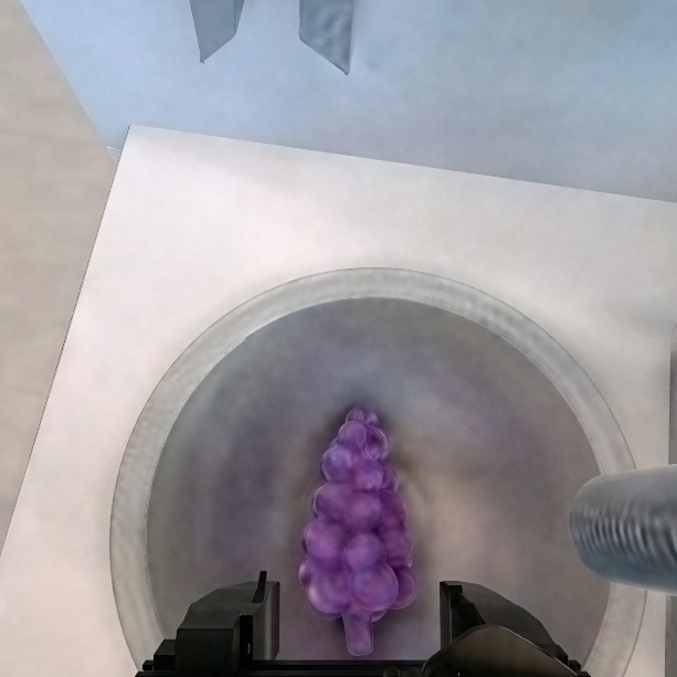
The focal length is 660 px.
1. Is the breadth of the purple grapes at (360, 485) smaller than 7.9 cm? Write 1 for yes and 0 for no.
1
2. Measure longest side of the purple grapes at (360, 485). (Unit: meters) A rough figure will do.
That's around 0.08 m.
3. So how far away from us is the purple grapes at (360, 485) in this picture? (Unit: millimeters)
Roughly 229 mm from the viewpoint.
